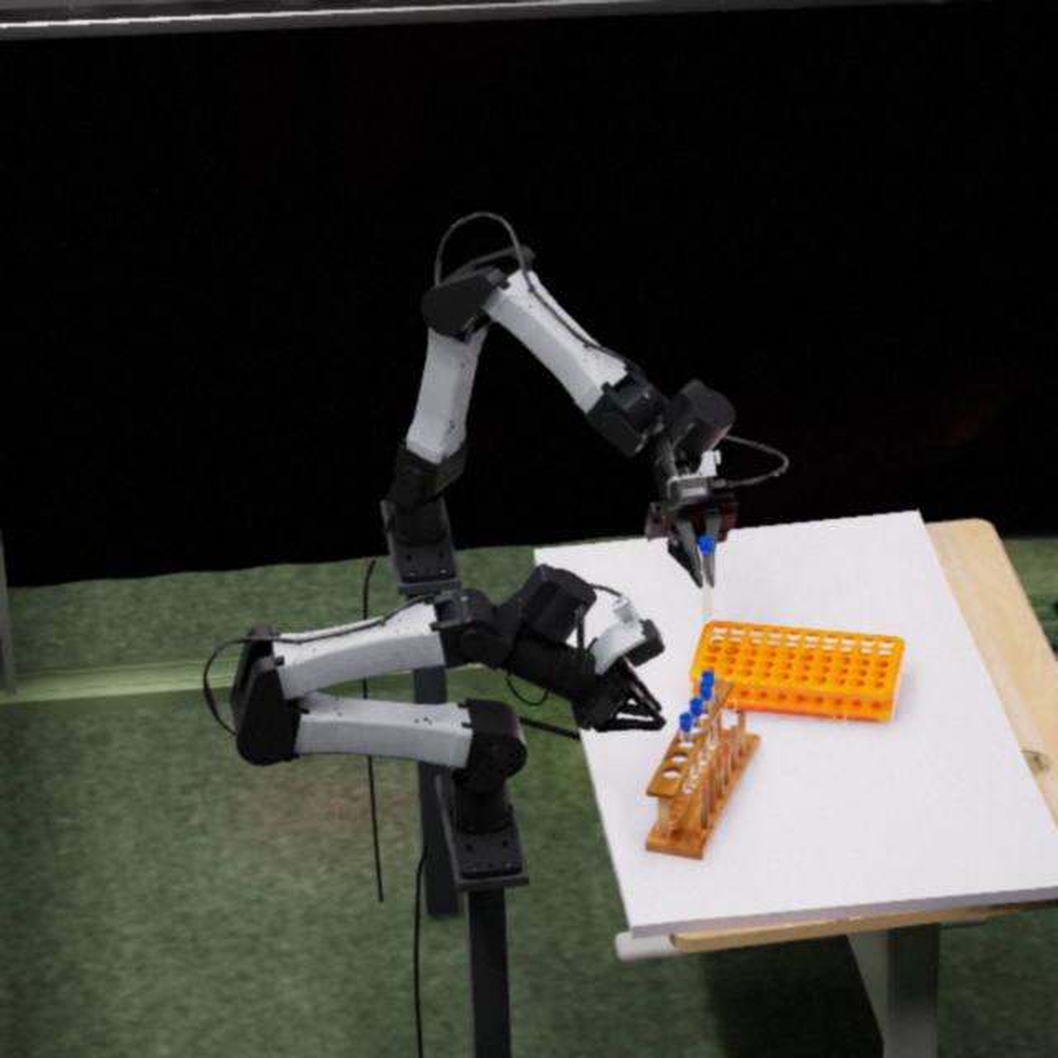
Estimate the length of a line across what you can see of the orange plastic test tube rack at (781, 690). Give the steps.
Physical size ≈ 24.5 cm
Edges: (693, 662), (900, 681)
Size in the image = √((900 - 693)² + (681 - 662)²) = 208 px
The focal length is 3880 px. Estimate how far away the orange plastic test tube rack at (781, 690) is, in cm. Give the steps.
Depth = focal length × physical size / size in the image = 3880 × 24.5 / 208 = 457.0 cm
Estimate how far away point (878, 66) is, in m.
5.601
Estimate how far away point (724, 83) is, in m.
5.632
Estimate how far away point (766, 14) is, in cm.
556.4
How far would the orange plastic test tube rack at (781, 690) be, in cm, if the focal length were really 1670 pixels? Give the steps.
Depth = focal length × physical size / size in the image = 1670 × 24.5 / 208 = 196.7 cm
